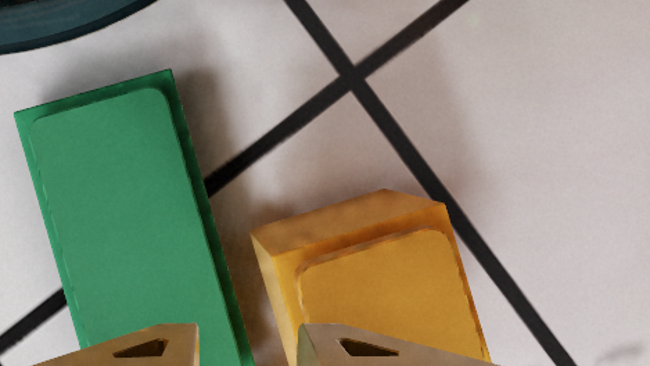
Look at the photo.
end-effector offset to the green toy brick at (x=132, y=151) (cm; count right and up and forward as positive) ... -1.9, 0.5, 5.1
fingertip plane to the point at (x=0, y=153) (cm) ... 7.2
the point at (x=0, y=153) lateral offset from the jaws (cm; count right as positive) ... -5.0
